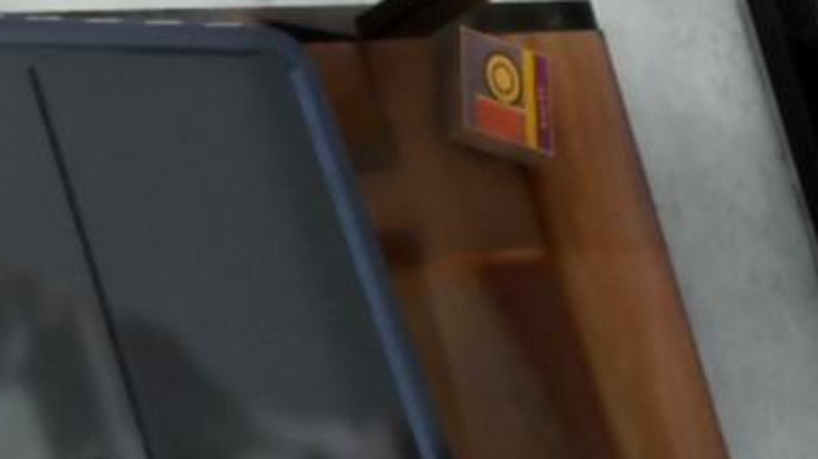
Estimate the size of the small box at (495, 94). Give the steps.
Actual size ≈ 8.5 cm
Opposite edges: (494, 38), (498, 155)
Apparent size = √((498 - 494)² + (155 - 38)²) = 117 px
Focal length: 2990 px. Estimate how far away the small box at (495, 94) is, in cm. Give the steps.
Distance from the camera = focal length · actual size / apparent size = 2990 · 8.5 / 117 = 217.2 cm
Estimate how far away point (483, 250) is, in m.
2.117
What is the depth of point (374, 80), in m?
2.107
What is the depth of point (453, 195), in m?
2.117
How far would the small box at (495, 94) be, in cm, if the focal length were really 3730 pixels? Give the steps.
Distance from the camera = focal length · actual size / apparent size = 3730 · 8.5 / 117 = 271.0 cm
